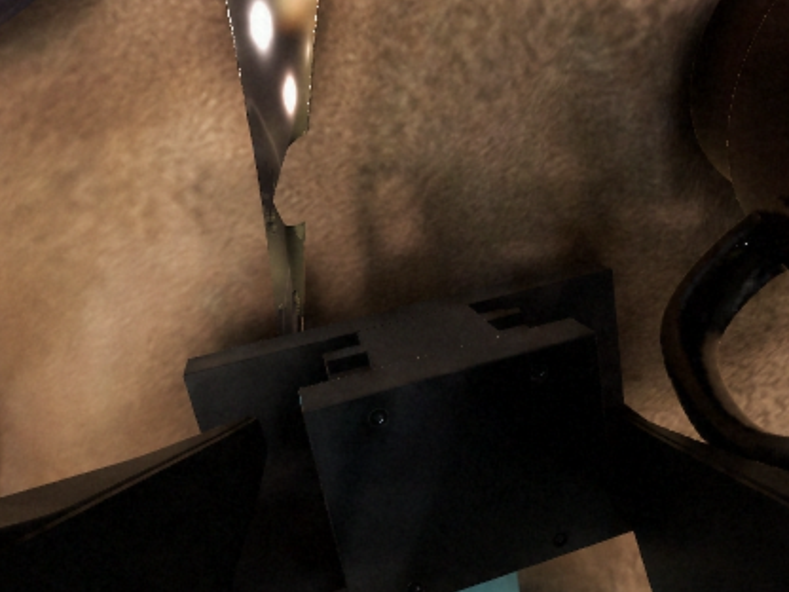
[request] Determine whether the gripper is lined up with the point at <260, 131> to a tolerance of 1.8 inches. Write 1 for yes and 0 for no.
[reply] 0
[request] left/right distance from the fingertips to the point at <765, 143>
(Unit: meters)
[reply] For the point at <765, 143>: 0.05 meters to the right.
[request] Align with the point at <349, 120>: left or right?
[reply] My answer: left.
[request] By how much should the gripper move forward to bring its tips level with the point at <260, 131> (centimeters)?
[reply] Around 3 centimeters to go.
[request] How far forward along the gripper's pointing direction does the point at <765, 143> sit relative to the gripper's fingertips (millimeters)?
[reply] Looks like 15 millimeters.
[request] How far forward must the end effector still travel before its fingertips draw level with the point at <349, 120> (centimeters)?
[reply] The point at <349, 120>: 3 centimeters.
